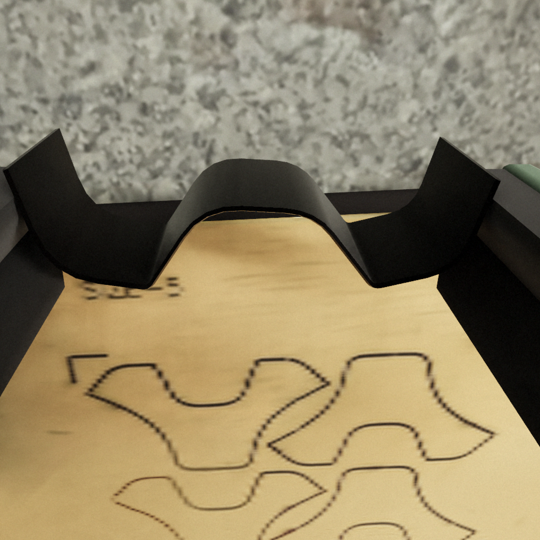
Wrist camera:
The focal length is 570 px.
Which is closer to the camera if you compare the spot at pixel (x=323, y=68) and the bent black strip at (x=466, y=190)? Tell me briefly. The bent black strip at (x=466, y=190), it seems.
distance camera the spot at pixel (x=33, y=65)
Tell me briefly. Its depth is about 140 mm.
Could you estimate how far the spot at pixel (x=362, y=428) is from the camera? Tell me briefly. The spot at pixel (x=362, y=428) sits about 174 mm away.
What's the depth to the spot at pixel (x=526, y=16)? Tell me briefly. Maybe 143 mm.
What's the depth to the spot at pixel (x=204, y=338)? Tell me briefly. It's 156 mm away.
How far is the spot at pixel (x=526, y=16) located from the bent black strip at (x=466, y=190)? Tell me briefly. That's roughly 83 mm.
is the spot at pixel (x=507, y=9) further away than 90 mm from cam
Reply YES or NO. YES
